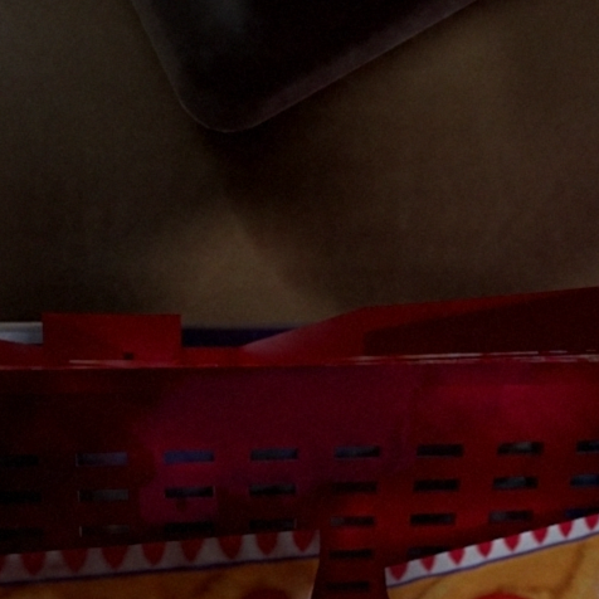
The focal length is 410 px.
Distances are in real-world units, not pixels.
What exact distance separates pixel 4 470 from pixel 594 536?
0.18 m

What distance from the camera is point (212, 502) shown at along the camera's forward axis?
10.8 cm

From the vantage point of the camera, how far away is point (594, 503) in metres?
0.15

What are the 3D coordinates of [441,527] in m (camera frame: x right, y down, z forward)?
(0.040, 0.076, 0.132)

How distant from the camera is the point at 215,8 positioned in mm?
133

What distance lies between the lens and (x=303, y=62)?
0.15 m

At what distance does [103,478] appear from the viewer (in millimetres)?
98

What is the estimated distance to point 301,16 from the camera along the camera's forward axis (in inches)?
5.61

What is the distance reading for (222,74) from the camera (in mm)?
143

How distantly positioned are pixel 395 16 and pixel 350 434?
0.14 m

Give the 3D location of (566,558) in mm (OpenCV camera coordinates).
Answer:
(76, 83, 136)

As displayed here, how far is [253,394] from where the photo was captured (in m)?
0.11

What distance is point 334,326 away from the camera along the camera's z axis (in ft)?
0.07

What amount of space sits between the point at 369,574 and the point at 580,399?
0.08 m

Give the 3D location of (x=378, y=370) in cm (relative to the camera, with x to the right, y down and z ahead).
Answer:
(1.8, 2.5, 12.6)
